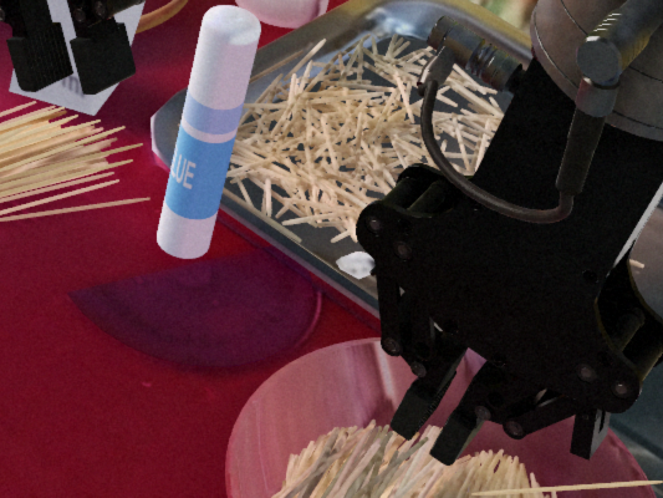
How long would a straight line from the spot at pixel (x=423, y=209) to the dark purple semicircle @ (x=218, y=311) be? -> 0.191 metres
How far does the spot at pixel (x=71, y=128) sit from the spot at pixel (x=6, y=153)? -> 0.033 metres
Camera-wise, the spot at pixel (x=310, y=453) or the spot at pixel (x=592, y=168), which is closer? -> The spot at pixel (x=592, y=168)
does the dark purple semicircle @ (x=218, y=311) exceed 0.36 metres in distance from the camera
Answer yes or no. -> Yes
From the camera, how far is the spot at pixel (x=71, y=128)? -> 0.728 metres
